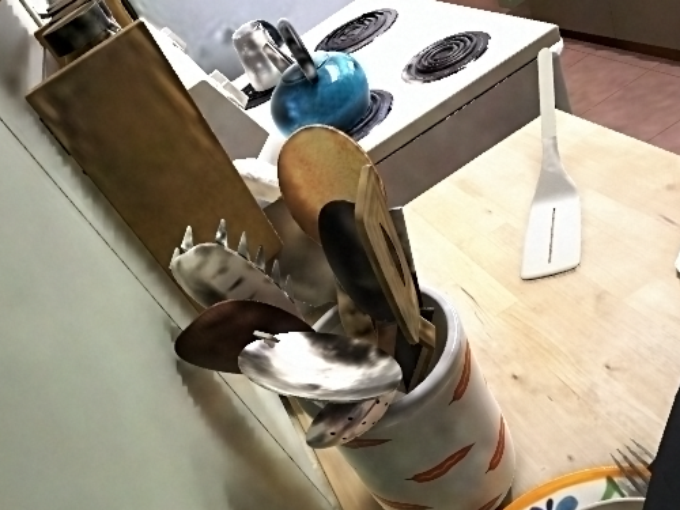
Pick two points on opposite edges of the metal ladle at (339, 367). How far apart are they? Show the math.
Physical span ≈ 8.3 cm
Endpoints: (238, 365), (400, 369)
Apparent span = sqrt((400 - 238)^2 + (369 - 365)^2) = 162 px
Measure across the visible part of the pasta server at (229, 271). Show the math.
Physical span ≈ 9.5 cm
Endpoints: (181, 244), (300, 312)
Apparent span = sqrt((300 - 181)^2 + (312 - 244)^2) = 137 px
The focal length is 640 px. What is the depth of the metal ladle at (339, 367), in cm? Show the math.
Distance = focal length * physical span / apparent span = 640 * 8.3 / 162 = 32.8 cm
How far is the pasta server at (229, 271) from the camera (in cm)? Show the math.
Distance = focal length * physical span / apparent span = 640 * 9.5 / 137 = 44.4 cm
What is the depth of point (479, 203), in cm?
84.4
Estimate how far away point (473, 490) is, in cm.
50.4
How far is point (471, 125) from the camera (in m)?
1.134
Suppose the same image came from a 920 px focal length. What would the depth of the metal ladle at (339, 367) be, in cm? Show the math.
Distance = focal length * physical span / apparent span = 920 * 8.3 / 162 = 47.1 cm
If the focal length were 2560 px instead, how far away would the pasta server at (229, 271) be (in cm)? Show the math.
Distance = focal length * physical span / apparent span = 2560 * 9.5 / 137 = 177.5 cm
